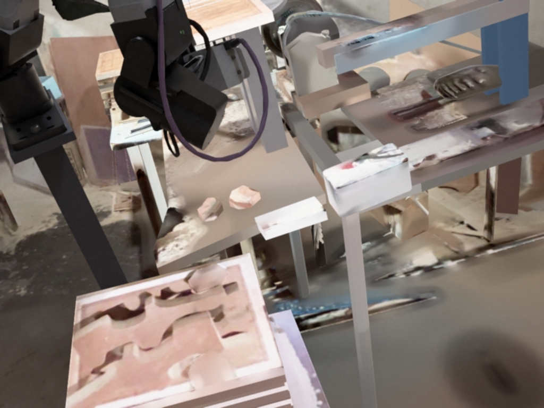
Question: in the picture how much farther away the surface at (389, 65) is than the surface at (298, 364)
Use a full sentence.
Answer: How much farther the surface at (389, 65) is than the surface at (298, 364) from the camera: 1103 mm.

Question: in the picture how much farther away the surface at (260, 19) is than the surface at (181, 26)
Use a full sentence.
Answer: How much farther the surface at (260, 19) is than the surface at (181, 26) from the camera: 268 mm.

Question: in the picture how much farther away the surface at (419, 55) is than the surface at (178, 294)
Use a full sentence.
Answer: How much farther the surface at (419, 55) is than the surface at (178, 294) from the camera: 1103 mm.

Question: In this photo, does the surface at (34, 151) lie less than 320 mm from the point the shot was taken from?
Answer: no

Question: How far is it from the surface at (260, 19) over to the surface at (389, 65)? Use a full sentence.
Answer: Measured point to point, the surface at (260, 19) and the surface at (389, 65) are 1085 mm apart.

